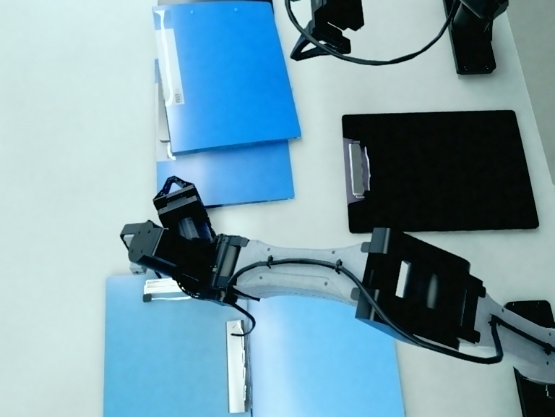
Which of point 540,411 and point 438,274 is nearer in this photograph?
point 438,274

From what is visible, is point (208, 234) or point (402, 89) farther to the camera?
point (402, 89)

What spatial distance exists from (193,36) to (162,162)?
249 millimetres

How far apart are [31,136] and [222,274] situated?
53.8 centimetres

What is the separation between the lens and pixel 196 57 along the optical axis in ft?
2.957

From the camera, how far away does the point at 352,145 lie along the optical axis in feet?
2.862

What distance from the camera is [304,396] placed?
742mm

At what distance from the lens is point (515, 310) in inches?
29.91

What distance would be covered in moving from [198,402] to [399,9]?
0.814 m

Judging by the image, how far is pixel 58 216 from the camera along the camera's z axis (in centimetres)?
85.6

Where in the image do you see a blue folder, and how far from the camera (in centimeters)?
[217,71], 89.6 centimeters

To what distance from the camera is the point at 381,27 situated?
967 mm

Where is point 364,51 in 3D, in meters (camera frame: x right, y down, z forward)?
(0.168, -0.304, 0.950)

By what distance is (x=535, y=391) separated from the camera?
2.365ft

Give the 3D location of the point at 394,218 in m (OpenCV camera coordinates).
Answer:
(0.198, 0.018, 0.827)

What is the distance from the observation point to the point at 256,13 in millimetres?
956

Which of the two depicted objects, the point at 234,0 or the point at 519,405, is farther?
the point at 234,0

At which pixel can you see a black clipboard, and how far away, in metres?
(454, 184), 0.843 metres

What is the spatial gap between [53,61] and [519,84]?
0.892 metres
